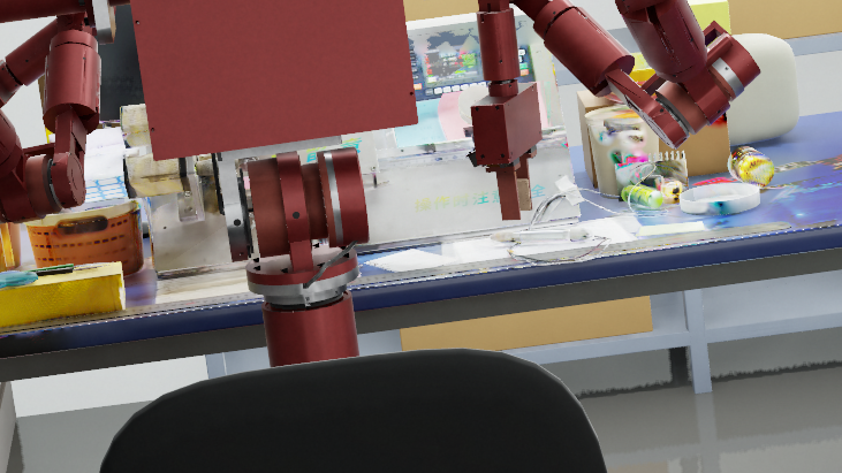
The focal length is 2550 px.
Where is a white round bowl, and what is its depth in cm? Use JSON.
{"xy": [743, 200], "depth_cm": 324.2}
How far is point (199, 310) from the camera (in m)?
3.098
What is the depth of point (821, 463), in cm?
456.4
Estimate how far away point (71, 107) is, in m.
3.001
